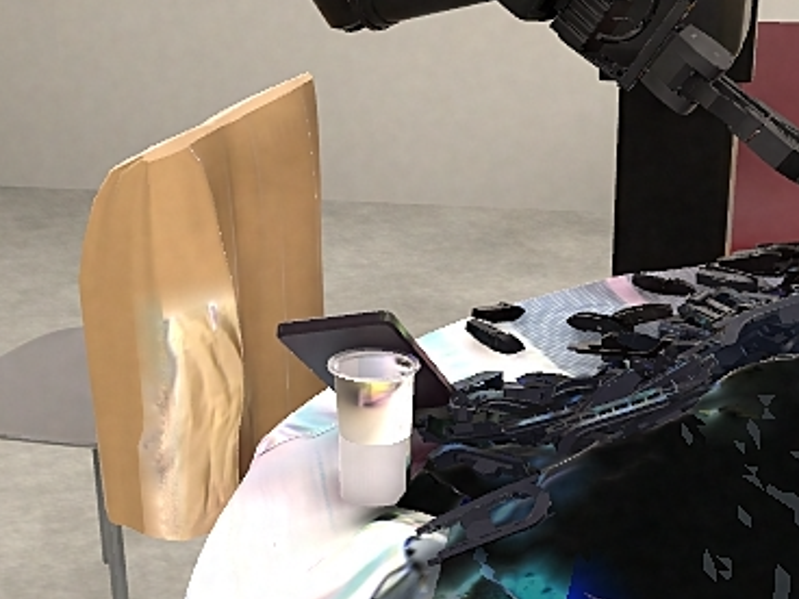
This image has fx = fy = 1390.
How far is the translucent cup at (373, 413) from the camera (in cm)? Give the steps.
Real size ≈ 9.7 cm
Opposite edges: (373, 347), (373, 505)
Apparent size = 505 - 347 = 158 px
Depth = focal length × real size / apparent size = 1390 × 9.7 / 158 = 85.3 cm
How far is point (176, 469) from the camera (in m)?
1.638
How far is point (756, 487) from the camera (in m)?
0.729
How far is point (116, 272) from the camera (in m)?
1.587
